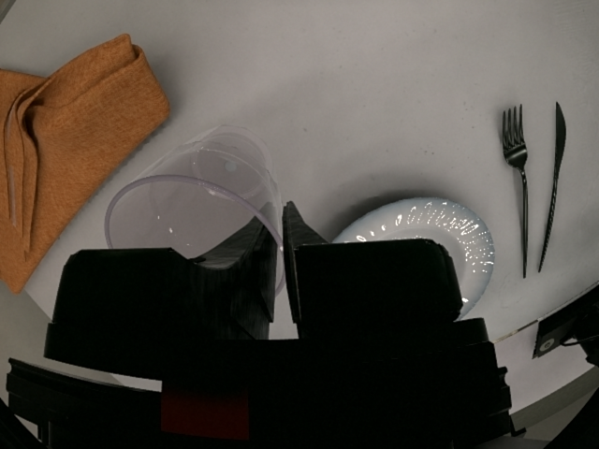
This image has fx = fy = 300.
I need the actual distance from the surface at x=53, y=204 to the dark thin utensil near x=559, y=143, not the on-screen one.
52 centimeters
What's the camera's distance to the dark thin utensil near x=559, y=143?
22 centimeters
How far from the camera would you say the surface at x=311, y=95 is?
22 centimeters
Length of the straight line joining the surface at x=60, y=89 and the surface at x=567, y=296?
64 centimeters
